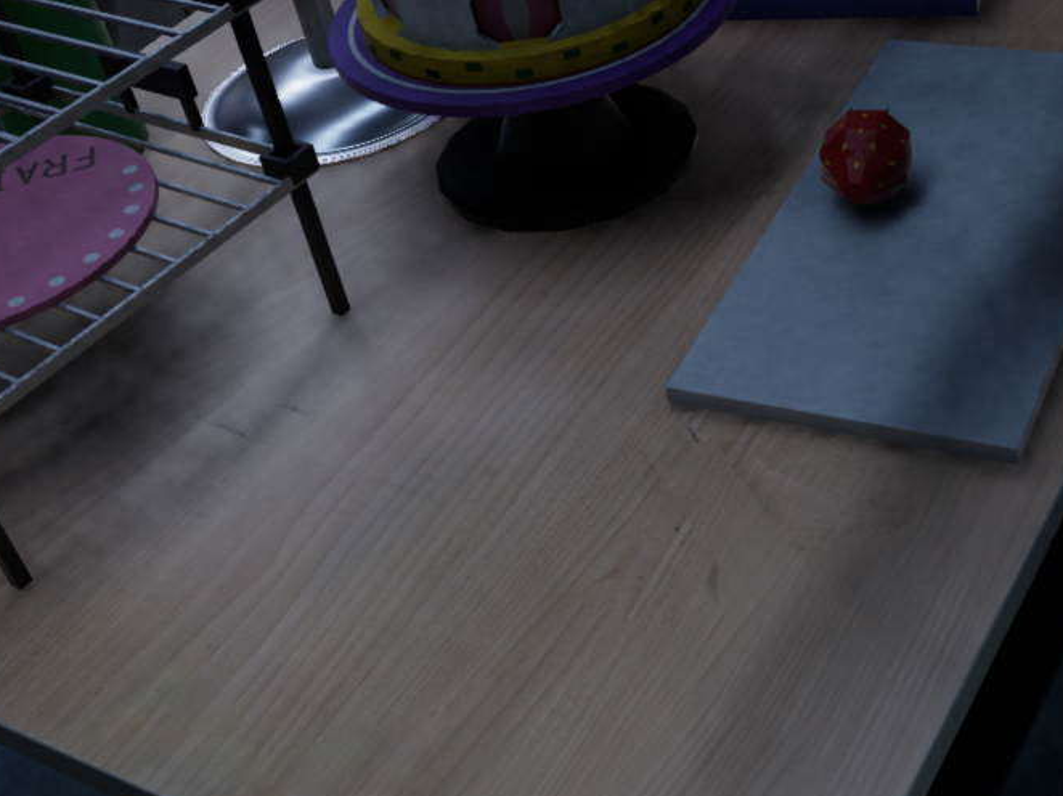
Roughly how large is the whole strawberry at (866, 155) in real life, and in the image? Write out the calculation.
Physical size ≈ 3.9 cm
Endpoints: (820, 155), (912, 155)
Size in pixels = 912 - 820 = 92 px
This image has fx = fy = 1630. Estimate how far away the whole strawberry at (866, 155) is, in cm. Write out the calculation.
Distance = focal length * physical size / size in pixels = 1630 * 3.9 / 92 = 69.1 cm
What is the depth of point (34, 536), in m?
0.620
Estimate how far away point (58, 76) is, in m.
0.575
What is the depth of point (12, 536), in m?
0.622
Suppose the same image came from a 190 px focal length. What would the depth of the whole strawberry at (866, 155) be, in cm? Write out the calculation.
Distance = focal length * physical size / size in pixels = 190 * 3.9 / 92 = 8.1 cm
